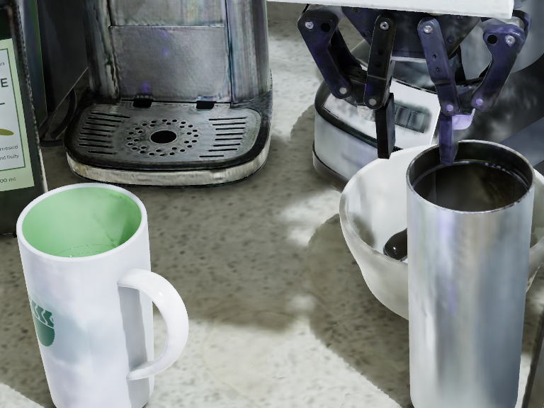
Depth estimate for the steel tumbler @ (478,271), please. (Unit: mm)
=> ~1071 mm
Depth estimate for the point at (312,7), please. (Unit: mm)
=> ~1038 mm
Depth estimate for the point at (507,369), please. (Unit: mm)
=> ~1134 mm
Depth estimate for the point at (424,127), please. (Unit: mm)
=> ~1315 mm
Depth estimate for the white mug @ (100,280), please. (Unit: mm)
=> ~1102 mm
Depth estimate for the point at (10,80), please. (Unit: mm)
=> ~1289 mm
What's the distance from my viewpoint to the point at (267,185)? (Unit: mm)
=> ~1405 mm
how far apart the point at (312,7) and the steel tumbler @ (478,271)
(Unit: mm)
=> ~193 mm
